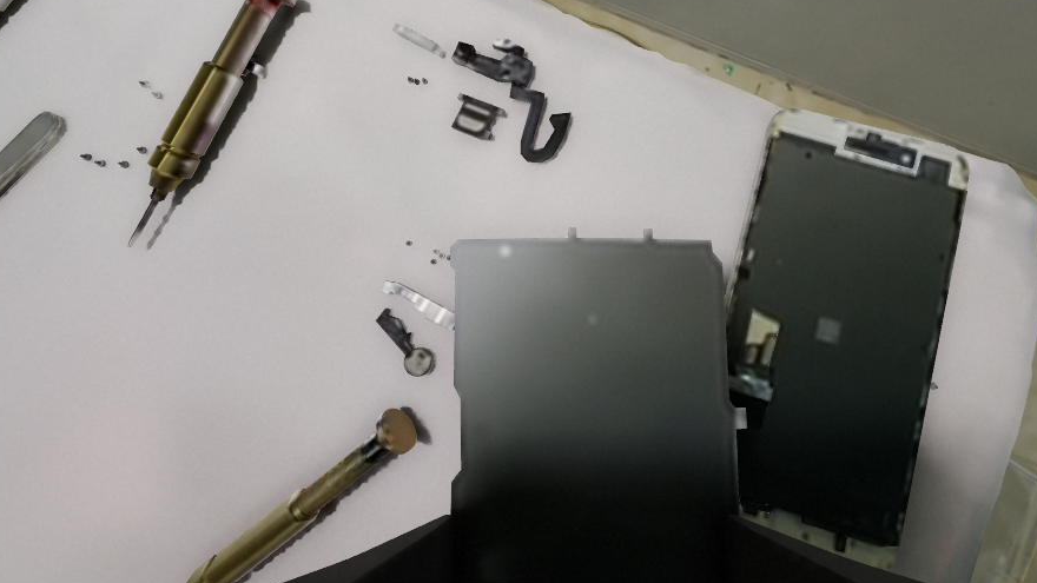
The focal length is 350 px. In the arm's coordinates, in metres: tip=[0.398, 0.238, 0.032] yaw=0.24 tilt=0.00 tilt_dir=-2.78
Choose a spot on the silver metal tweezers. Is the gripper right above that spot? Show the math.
Silver metal tweezers: at (5, 174)
Spot straight below the gripper: (584, 457)
Error right in the picture ≈ -0.219 m
Error up in the picture ≈ 0.104 m
Picture right, in the arm's axes = (cos(yaw), sin(yaw)) = (cos(0.24), sin(0.24)) = (0.971, 0.238)
Picture up, in the arm's axes = (-sin(yaw), cos(yaw)) = (-0.238, 0.971)
Move = error right × picture right + error up × picture up = -0.219 × (0.971, 0.238) + 0.104 × (-0.238, 0.971) = (-0.237, 0.049) m
Goal = tip + move = (0.398, 0.238) + (-0.237, 0.049) = (0.161, 0.287) m
Length of the move = √((-0.237)² + 0.049²) = 0.242 m
Lined up (within 0.02 m)? 0.242 ≥ 0.02, so no
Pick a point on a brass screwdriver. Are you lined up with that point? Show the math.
Brass screwdriver: at (249, 551)
Spot straight below the gripper: (584, 457)
Error right in the picture ≈ -0.108 m
Error up in the picture ≈ -0.023 m
Picture right, in the arm's axes = (cos(yaw), sin(yaw)) = (cos(0.24), sin(0.24)) = (0.971, 0.238)
Picture up, in the arm's axes = (-sin(yaw), cos(yaw)) = (-0.238, 0.971)
Move = error right × picture right + error up × picture up = -0.108 × (0.971, 0.238) + (-0.023) × (-0.238, 0.971) = (-0.099, -0.048) m
Goal = tip + move = (0.398, 0.238) + (-0.099, -0.048) = (0.299, 0.190) m
Length of the move = √((-0.099)² + (-0.048)²) = 0.110 m
Lined up (within 0.02 m)? 0.110 ≥ 0.02, so no
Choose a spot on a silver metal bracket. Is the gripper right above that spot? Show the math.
Silver metal bracket: at (435, 311)
Spot straight below the gripper: (584, 457)
Error right in the picture ≈ -0.054 m
Error up in the picture ≈ 0.051 m
Picture right, in the arm's axes = (cos(yaw), sin(yaw)) = (cos(0.24), sin(0.24)) = (0.971, 0.238)
Picture up, in the arm's axes = (-sin(yaw), cos(yaw)) = (-0.238, 0.971)
Move = error right × picture right + error up × picture up = -0.054 × (0.971, 0.238) + 0.051 × (-0.238, 0.971) = (-0.065, 0.037) m
Goal = tip + move = (0.398, 0.238) + (-0.065, 0.037) = (0.333, 0.275) m
Length of the move = √((-0.065)² + 0.037²) = 0.075 m
Lined up (within 0.02 m)? 0.075 ≥ 0.02, so no
